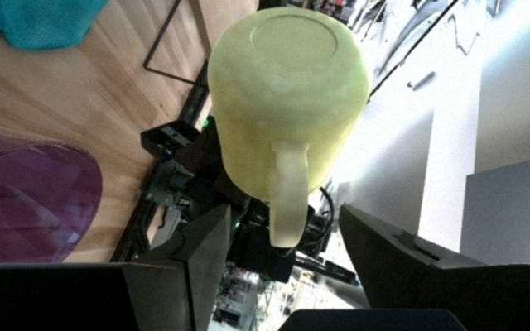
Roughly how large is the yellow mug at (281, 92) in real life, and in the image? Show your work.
Actual size ≈ 10.7 cm
Opposite edges: (236, 185), (320, 13)
Size in pixels = √((320 − 236)² + (185 − 13)²) = 191 px
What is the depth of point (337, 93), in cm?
9.2
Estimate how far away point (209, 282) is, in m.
0.078
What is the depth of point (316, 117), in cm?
9.2
